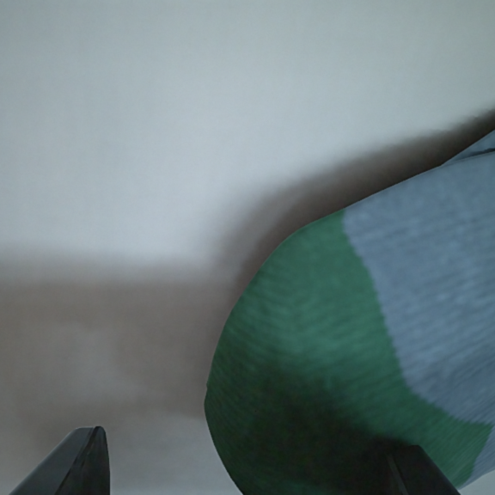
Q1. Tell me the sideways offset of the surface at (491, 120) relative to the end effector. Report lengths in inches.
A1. I'd say 1.3 in right.

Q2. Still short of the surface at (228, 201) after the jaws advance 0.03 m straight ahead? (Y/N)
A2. N

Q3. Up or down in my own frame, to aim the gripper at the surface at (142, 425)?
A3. Move down.

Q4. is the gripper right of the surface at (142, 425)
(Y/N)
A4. Y

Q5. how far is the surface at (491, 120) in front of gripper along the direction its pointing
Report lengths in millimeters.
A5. About 7 mm along the axis.

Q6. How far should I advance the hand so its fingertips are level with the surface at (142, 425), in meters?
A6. Approx. 0.033 m.

